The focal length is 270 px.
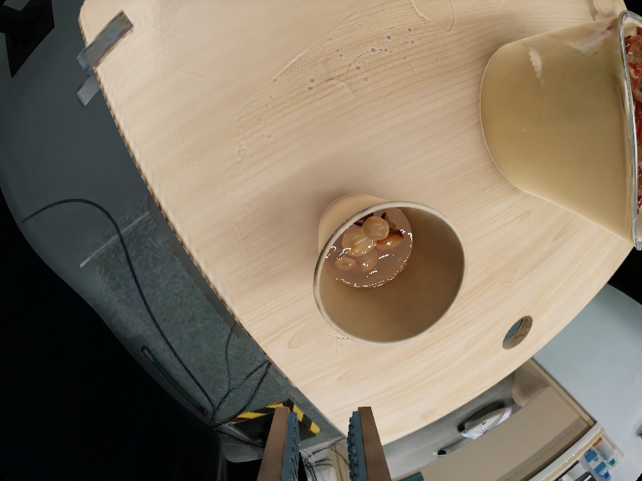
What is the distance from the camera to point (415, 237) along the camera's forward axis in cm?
15.9

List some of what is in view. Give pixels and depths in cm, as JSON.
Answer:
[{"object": "brown paper cup", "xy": [367, 285], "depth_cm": 16.9}]

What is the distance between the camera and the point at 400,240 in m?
0.162

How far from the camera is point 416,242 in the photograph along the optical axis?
0.158 meters

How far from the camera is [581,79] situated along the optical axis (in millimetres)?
76

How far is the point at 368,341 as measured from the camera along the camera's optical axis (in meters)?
0.122

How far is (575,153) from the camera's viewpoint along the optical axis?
0.331 feet

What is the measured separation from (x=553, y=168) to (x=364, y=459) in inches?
7.27

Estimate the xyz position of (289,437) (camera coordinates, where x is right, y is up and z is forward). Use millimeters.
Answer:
(-10, -66, 74)

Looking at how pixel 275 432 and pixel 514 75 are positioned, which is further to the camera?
pixel 514 75

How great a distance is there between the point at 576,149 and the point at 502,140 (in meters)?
0.066

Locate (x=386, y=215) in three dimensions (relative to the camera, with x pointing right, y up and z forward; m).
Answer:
(0.038, 0.015, 0.156)

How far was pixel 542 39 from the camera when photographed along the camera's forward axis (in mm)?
99

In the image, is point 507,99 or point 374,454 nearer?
point 374,454

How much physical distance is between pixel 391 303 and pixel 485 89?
174 millimetres

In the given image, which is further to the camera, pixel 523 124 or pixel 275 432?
pixel 523 124

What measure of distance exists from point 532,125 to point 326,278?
162mm

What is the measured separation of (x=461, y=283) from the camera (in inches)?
4.72
